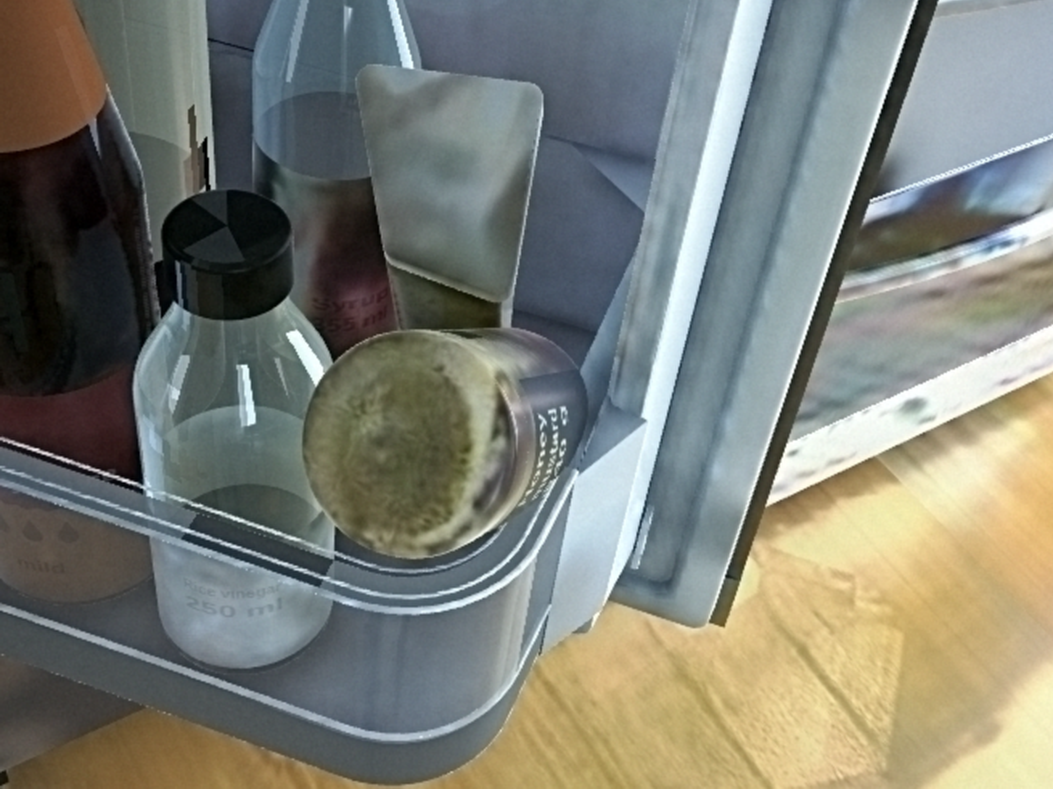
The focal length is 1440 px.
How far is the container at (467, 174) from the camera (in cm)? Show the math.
True size: about 4.3 cm
Edge pixels: (374, 197), (528, 197)
Size in the image = 528 - 374 = 154 px
Depth = focal length * true size / size in the image = 1440 * 4.3 / 154 = 40.2 cm
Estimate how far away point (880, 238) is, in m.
1.438
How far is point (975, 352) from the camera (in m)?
1.751
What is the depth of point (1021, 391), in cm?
193.8
